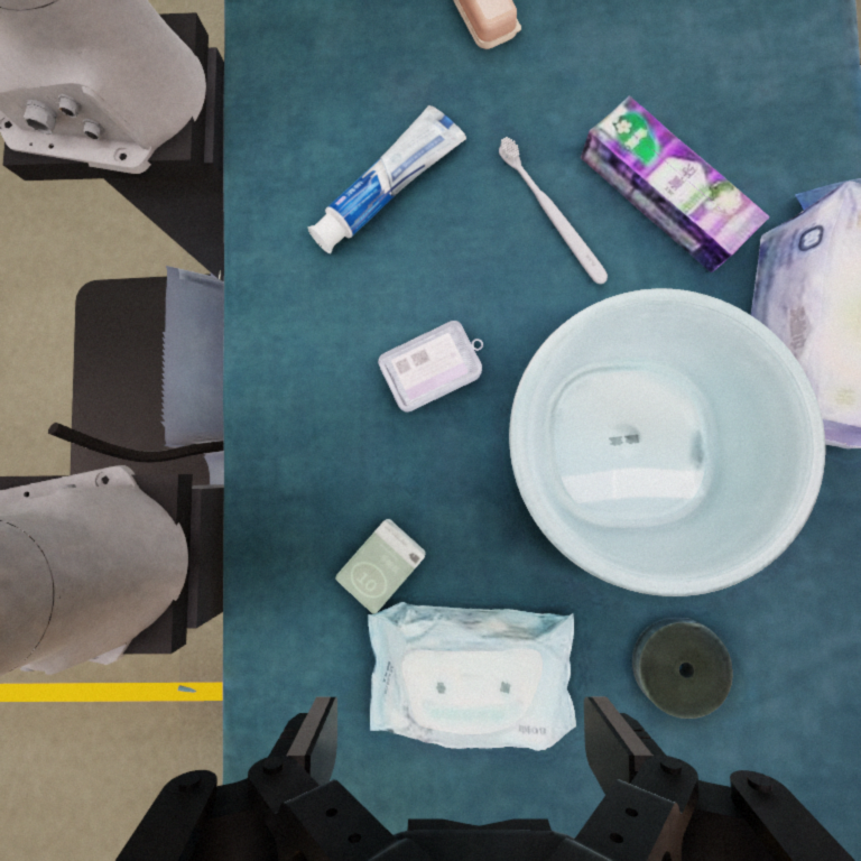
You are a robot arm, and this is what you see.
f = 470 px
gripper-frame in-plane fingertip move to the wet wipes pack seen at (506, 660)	Right by 0.055 m / down by 0.075 m
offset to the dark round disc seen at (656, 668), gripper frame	Right by 0.201 m / down by 0.095 m / forward by 0.282 m
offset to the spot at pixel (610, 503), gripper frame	Right by 0.169 m / up by 0.057 m / forward by 0.296 m
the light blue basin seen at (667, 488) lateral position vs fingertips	Right by 0.226 m
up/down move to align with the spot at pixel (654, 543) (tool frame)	Up by 0.021 m
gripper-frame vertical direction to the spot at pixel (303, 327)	Up
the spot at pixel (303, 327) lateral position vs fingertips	Left by 0.146 m
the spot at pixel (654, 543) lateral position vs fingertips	Right by 0.203 m
